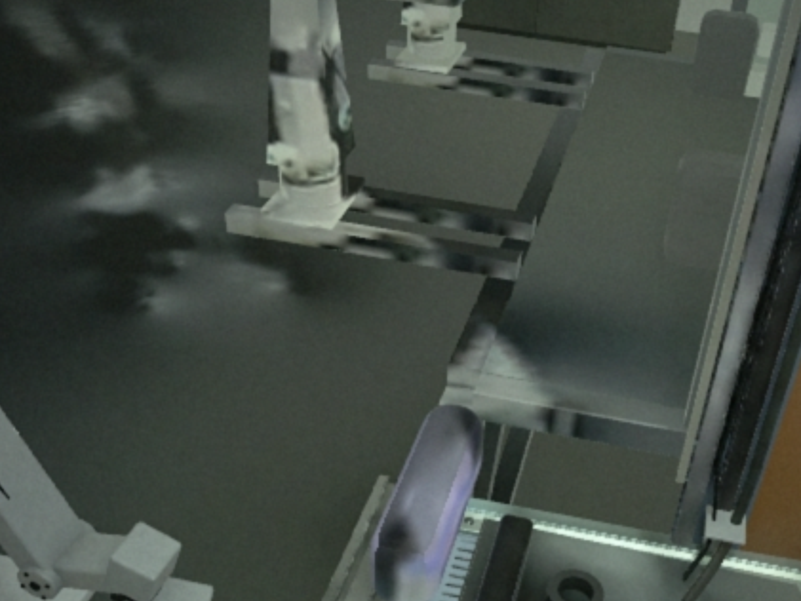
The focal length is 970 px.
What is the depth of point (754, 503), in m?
0.89
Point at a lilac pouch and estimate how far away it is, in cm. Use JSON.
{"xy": [432, 484], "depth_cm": 83.4}
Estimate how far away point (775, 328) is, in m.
0.77
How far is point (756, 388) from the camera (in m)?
0.80
